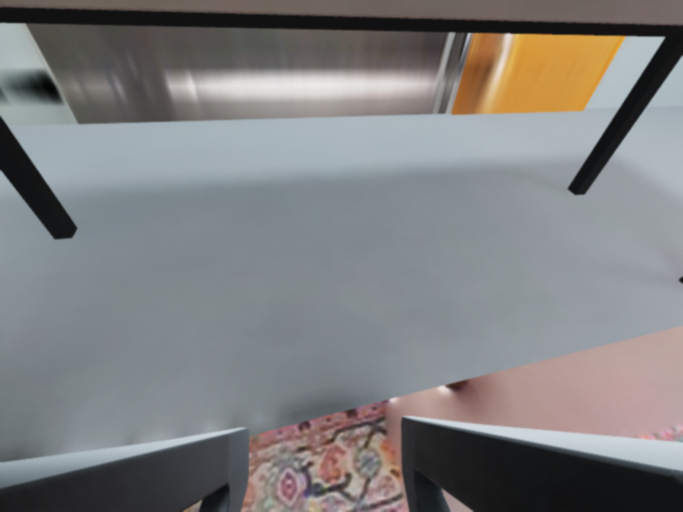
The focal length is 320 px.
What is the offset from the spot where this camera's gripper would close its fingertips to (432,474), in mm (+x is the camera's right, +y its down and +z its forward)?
(21, -12, -27)

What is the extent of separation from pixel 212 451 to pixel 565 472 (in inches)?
2.31

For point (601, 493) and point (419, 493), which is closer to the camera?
point (601, 493)

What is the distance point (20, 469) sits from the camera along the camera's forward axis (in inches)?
1.29

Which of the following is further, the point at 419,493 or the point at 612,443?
the point at 419,493

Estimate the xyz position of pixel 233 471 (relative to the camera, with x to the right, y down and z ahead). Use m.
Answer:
(-0.024, 0.048, 0.072)

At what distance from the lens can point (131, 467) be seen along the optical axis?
0.130ft

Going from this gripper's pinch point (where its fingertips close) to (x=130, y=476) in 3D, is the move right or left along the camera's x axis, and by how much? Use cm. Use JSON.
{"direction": "left", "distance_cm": 2.2}

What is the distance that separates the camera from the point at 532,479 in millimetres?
31

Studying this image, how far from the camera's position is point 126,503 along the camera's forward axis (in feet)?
0.128

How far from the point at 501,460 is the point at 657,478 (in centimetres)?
1.9

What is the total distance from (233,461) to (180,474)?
0.081 feet

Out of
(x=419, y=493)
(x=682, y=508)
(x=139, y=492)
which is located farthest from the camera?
(x=419, y=493)

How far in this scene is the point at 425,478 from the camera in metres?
0.070

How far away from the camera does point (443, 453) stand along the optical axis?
5.3 centimetres

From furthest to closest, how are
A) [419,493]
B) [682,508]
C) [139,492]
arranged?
[419,493] → [139,492] → [682,508]

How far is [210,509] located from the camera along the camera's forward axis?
6.8 centimetres

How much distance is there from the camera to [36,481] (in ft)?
0.093

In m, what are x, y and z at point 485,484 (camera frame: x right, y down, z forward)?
(0.017, 0.028, 0.039)

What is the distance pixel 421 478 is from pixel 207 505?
46mm

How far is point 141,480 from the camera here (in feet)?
0.137

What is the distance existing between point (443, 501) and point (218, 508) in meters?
0.048

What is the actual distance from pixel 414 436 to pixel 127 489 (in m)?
0.052

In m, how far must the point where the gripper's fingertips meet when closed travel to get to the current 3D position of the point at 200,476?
0.037

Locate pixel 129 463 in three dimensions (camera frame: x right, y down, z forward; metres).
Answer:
(-0.026, 0.025, 0.039)
